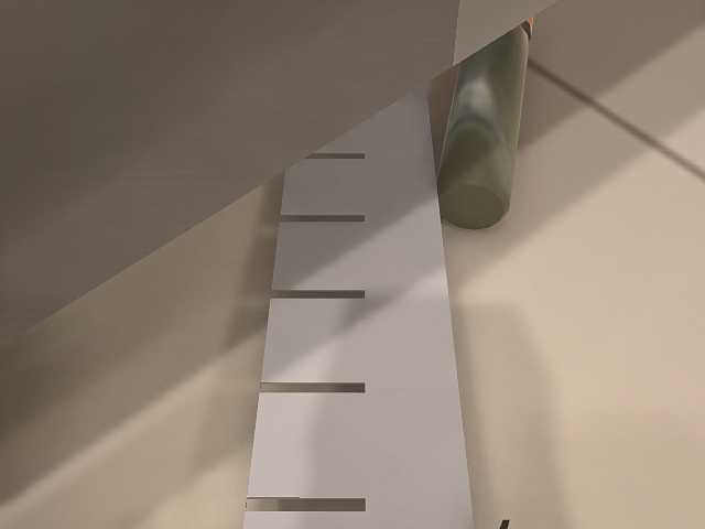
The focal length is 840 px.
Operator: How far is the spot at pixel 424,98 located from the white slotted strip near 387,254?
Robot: approx. 0.052 m
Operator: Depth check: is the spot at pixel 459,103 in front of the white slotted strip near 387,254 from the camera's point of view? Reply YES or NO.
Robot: NO
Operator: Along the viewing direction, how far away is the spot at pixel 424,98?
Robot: approx. 0.182 m
